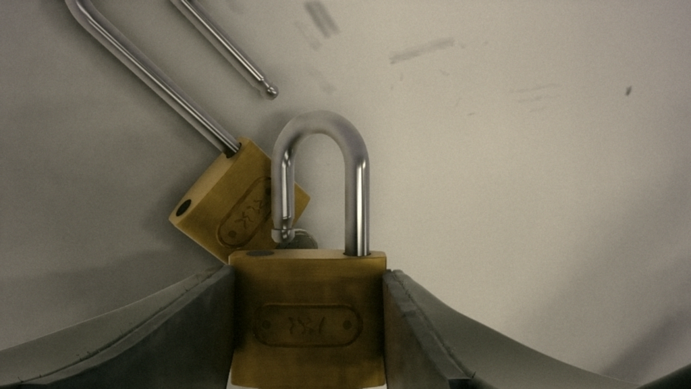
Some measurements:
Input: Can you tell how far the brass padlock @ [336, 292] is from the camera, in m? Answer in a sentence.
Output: I'd say 0.118 metres.
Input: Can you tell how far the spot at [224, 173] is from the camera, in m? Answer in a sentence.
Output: I'd say 0.133 metres.
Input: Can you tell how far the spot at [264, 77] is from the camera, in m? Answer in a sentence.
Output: I'd say 0.141 metres.
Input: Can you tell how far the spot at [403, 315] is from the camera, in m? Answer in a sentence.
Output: I'd say 0.084 metres.
